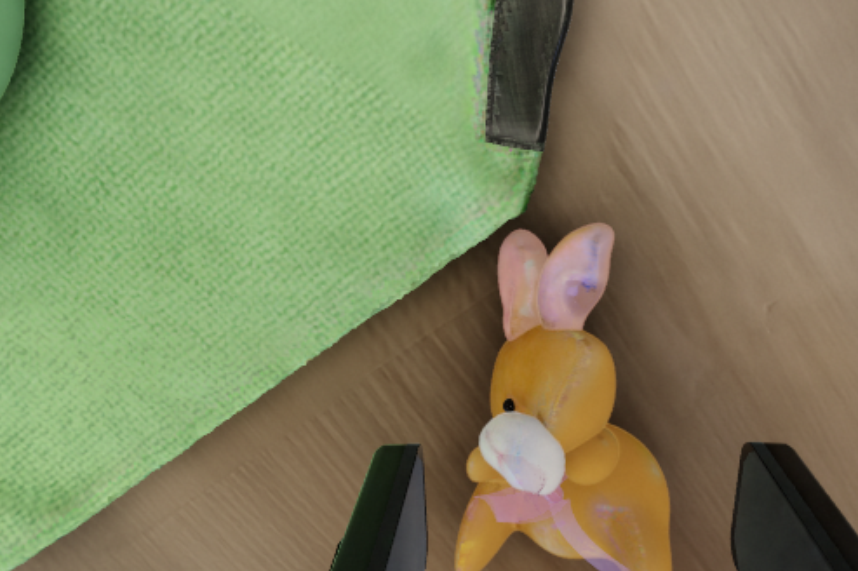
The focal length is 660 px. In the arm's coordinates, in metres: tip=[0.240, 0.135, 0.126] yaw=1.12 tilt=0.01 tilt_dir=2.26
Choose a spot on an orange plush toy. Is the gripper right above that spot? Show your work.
Orange plush toy: at (561, 409)
Going straight down, the gripper lands at: (562, 405)
Offset right in the picture ≈ 0.000 m
Offset up in the picture ≈ -0.001 m
Picture right, in the arm's axes = (cos(yaw), sin(yaw)) = (cos(1.12), sin(1.12)) = (0.436, 0.900)
Picture up, in the arm's axes = (-sin(yaw), cos(yaw)) = (-0.900, 0.436)
Move = offset right × picture right + offset up × picture up = 0.000 × (0.436, 0.900) + (-0.001) × (-0.900, 0.436) = (0.001, 0.000) m
Goal = tip + move = (0.240, 0.135) + (0.001, 0.000) = (0.241, 0.135) m
Distance to move = √(0.001² + 0.000²) = 0.001 m
Lined up (within 0.02 m)? 0.001 < 0.02, so yes
